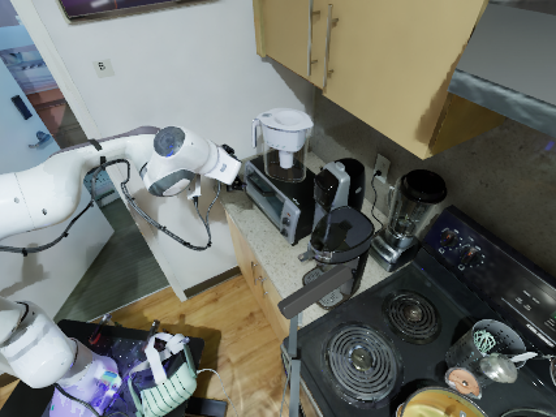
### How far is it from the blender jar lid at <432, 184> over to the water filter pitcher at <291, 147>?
0.483 meters

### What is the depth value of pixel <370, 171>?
1.341 meters

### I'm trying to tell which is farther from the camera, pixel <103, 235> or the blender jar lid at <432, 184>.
pixel <103, 235>

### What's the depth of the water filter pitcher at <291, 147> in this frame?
1.079 meters

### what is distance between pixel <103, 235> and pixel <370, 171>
2.105 meters

